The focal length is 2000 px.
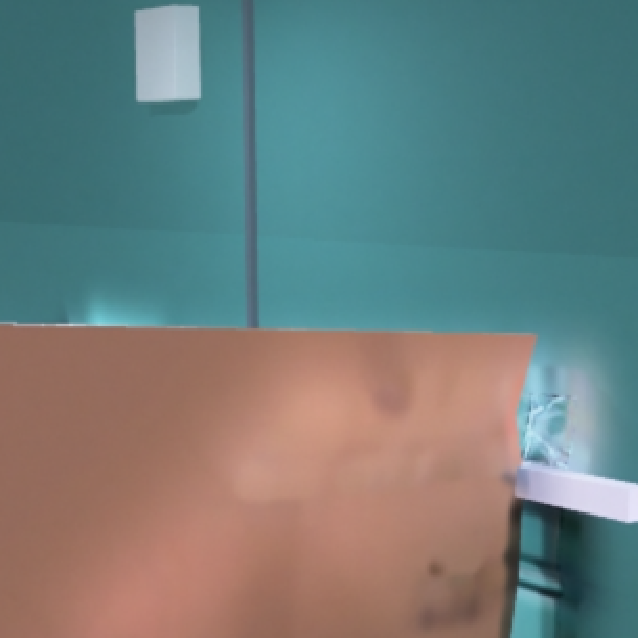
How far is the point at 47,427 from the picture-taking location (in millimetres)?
1188

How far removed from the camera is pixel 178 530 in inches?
49.07

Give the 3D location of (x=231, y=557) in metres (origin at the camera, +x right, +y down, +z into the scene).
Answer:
(-0.056, 0.152, 1.272)

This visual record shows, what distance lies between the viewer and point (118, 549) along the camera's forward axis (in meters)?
1.224

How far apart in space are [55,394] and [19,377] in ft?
0.084

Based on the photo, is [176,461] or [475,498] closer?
[176,461]

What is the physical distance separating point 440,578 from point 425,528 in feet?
0.134

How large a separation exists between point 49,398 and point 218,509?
5.57 inches

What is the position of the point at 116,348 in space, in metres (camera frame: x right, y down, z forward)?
(-0.122, 0.018, 1.207)

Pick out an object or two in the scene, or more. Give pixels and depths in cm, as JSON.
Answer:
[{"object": "large cardboard box", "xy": [254, 611], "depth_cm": 129.0}]

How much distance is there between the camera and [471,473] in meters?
1.382

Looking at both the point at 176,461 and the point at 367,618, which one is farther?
the point at 367,618

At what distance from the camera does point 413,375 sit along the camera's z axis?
1.330 meters

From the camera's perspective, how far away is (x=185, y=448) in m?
1.241

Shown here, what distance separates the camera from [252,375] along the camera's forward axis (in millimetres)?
1263

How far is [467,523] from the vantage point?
4.548 feet

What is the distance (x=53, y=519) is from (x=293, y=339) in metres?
0.196

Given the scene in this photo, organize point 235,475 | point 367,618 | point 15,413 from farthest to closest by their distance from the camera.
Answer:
point 367,618
point 235,475
point 15,413
